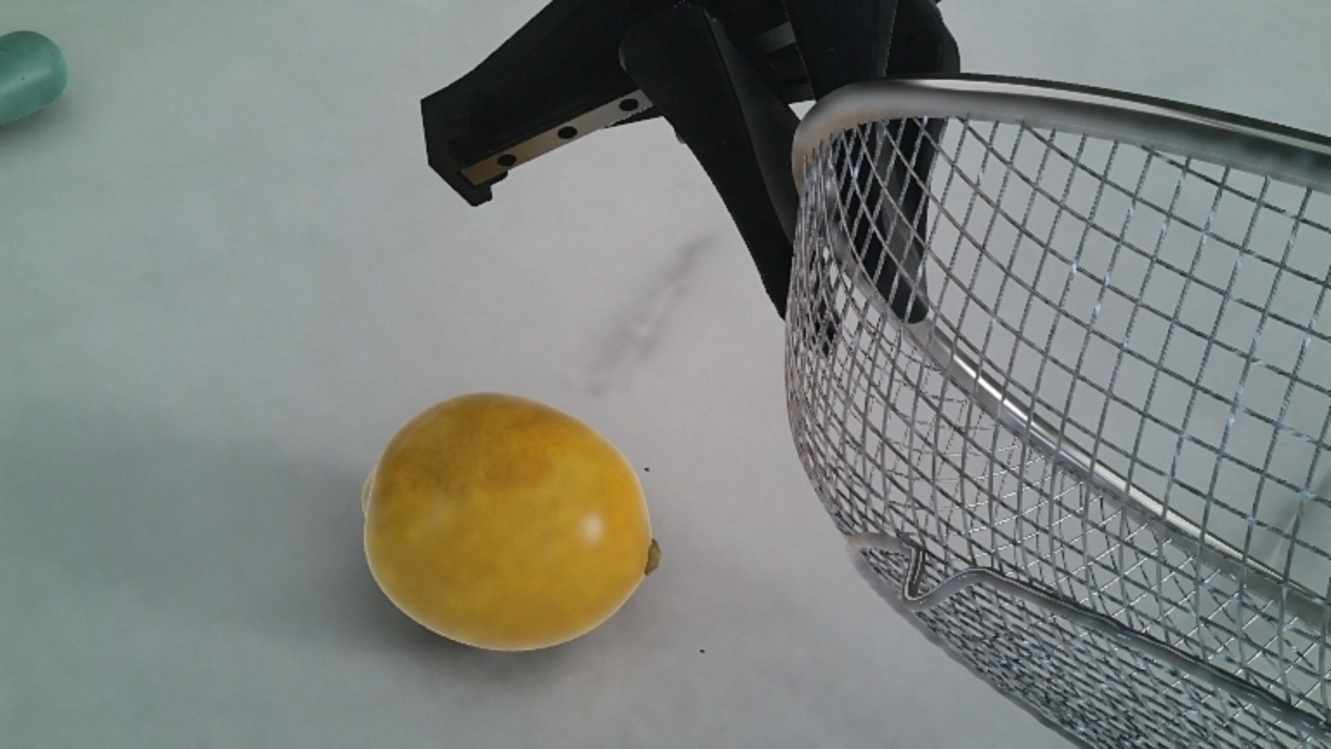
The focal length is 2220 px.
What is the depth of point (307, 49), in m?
0.694
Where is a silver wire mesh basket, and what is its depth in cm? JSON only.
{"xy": [1037, 103], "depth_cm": 30.9}
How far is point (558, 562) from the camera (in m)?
0.483
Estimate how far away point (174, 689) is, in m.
0.504
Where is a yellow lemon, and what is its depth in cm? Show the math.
Position in the image: (538, 540)
Edge pixels: (403, 424), (602, 622)
Apparent span = √((602 − 403)² + (622 − 424)²) = 281 px
Actual span ≈ 6.3 cm
Distance = focal length × actual span ÷ apparent span = 2220 × 6.3 ÷ 281 = 49.8 cm
